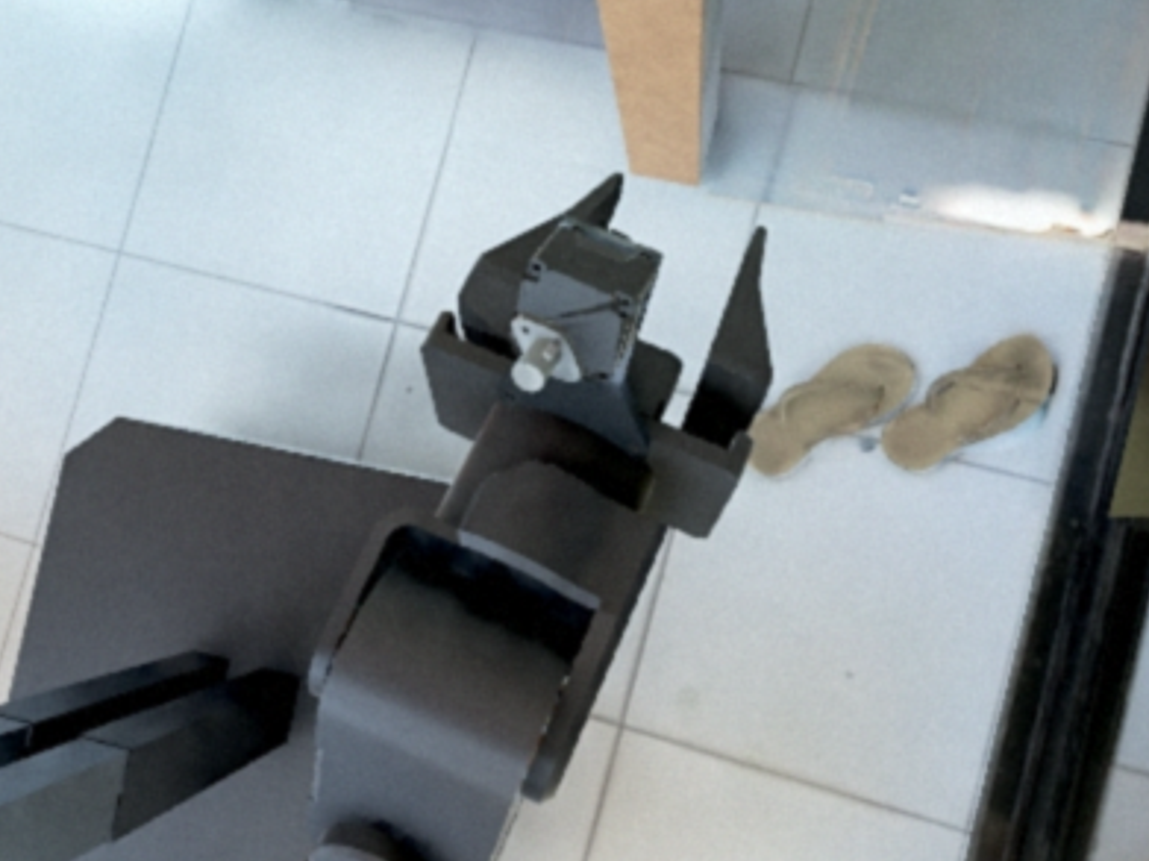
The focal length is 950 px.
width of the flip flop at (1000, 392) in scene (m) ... 0.1
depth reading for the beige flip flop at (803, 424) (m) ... 1.3
